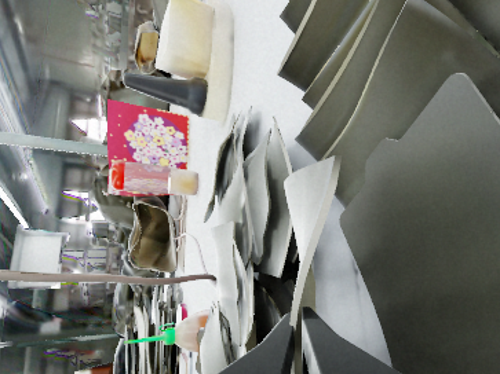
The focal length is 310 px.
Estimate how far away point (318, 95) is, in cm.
22.2
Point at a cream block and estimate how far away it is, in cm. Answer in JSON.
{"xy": [204, 36], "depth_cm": 54.9}
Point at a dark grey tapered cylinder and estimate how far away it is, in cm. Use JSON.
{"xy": [167, 90], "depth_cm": 54.5}
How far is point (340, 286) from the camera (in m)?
0.260
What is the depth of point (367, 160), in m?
0.201
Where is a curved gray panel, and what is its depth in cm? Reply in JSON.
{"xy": [470, 228], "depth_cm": 14.1}
